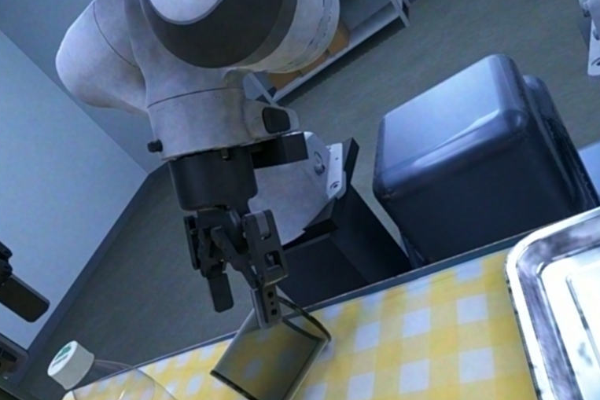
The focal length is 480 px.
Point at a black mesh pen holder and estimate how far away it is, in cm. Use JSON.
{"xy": [252, 372], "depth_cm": 44.5}
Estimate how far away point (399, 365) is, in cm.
43.2
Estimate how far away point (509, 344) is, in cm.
37.6
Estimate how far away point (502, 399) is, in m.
0.350
